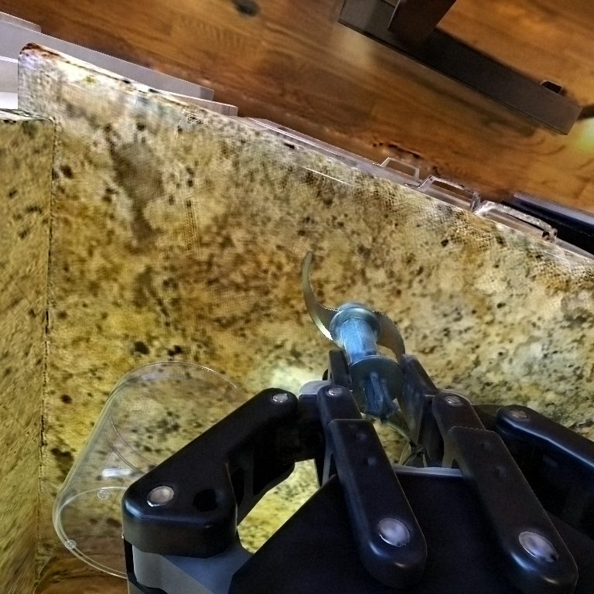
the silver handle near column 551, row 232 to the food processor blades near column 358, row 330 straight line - 0.27 m
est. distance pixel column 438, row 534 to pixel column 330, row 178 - 0.20 m
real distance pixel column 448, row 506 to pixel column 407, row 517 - 0.02 m
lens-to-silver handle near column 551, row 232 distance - 0.34 m
